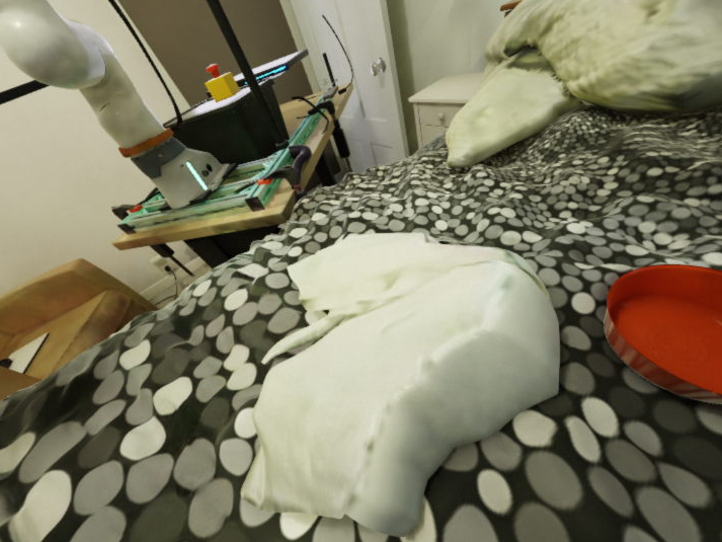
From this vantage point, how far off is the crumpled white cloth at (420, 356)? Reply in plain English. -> In this image, the depth of the crumpled white cloth at (420, 356) is roughly 7.5 in.
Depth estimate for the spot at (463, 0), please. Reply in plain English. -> The distance between the lens and the spot at (463, 0) is 40.5 in.
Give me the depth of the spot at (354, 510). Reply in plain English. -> As far as I can tell, the spot at (354, 510) is 6.3 in from the camera.
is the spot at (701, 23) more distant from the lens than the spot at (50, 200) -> no
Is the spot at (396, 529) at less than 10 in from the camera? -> yes
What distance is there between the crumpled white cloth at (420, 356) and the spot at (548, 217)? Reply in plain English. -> The estimated distance from the spot at (548, 217) to the crumpled white cloth at (420, 356) is 14.0 in.
